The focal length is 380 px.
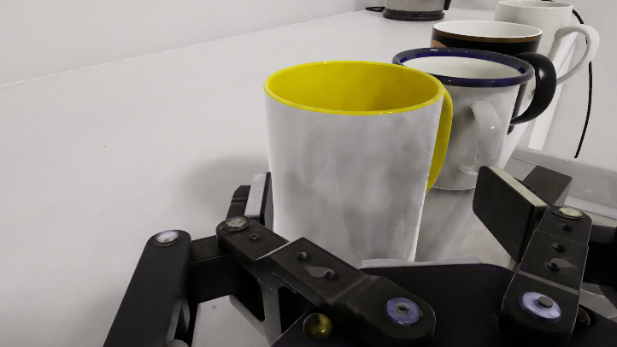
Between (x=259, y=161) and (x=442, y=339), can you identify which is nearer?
(x=442, y=339)

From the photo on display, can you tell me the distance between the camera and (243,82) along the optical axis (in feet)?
1.670

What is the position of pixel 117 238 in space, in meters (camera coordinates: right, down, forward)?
(-0.114, 0.039, 0.229)

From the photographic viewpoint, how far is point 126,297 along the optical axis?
8.3 centimetres

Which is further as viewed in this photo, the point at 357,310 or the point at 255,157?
the point at 255,157

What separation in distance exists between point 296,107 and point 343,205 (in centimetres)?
4.6

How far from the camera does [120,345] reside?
7.1 centimetres

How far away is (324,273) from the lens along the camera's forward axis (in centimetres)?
8.3

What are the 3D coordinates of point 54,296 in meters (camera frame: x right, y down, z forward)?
(-0.126, 0.061, 0.191)

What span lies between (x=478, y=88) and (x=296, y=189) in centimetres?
13.8

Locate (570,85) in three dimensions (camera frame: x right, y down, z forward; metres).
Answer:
(0.749, -0.253, 1.079)

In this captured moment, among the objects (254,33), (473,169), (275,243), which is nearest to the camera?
(275,243)

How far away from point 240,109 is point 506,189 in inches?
12.89

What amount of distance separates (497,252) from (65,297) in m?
0.449

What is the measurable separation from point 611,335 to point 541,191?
48.3 cm

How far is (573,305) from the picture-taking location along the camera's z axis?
0.231 ft

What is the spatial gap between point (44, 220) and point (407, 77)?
0.239m

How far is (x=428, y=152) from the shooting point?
0.539 feet

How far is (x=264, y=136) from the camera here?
1.170 feet

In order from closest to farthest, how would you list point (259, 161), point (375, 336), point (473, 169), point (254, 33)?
point (375, 336), point (473, 169), point (259, 161), point (254, 33)

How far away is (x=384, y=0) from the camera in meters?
1.283

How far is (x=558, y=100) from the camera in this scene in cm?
111.1

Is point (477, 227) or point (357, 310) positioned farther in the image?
point (477, 227)
